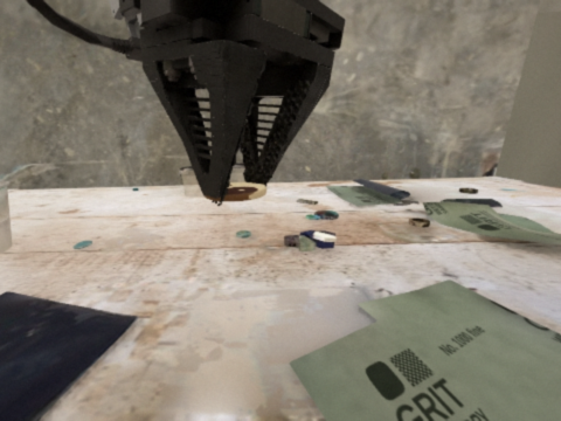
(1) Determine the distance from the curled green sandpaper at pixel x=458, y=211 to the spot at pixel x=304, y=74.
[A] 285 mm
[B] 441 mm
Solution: A
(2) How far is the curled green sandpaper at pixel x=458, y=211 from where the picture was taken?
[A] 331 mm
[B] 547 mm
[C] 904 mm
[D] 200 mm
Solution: A
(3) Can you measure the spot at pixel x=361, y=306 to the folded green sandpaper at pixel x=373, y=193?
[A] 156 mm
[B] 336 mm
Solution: B
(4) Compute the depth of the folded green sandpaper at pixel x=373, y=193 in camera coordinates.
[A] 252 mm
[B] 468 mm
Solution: B
